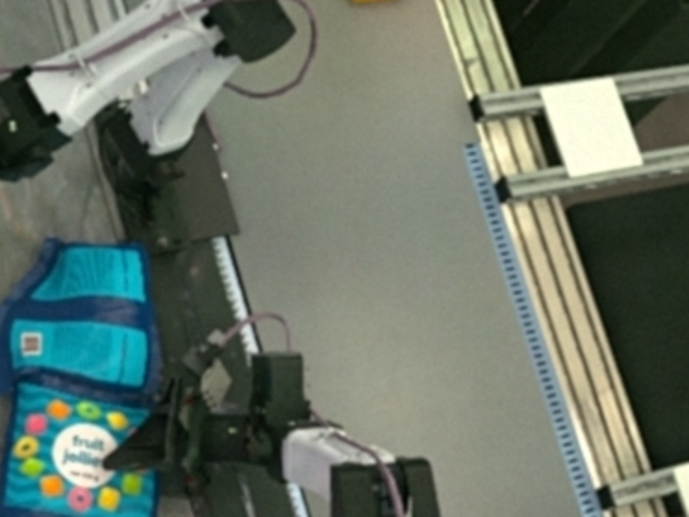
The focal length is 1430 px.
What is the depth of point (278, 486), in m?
1.683
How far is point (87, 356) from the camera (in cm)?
160.1
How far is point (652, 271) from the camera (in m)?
2.234
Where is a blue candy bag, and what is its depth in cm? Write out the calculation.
Pixel: (43, 484)
Edge pixels: (2, 452), (158, 478)
Size in the image = √((158 − 2)² + (478 − 452)²) = 158 px
Actual size ≈ 17.4 cm
Distance from the camera = focal length × actual size ÷ size in the image = 1430 × 17.4 ÷ 158 = 157.5 cm
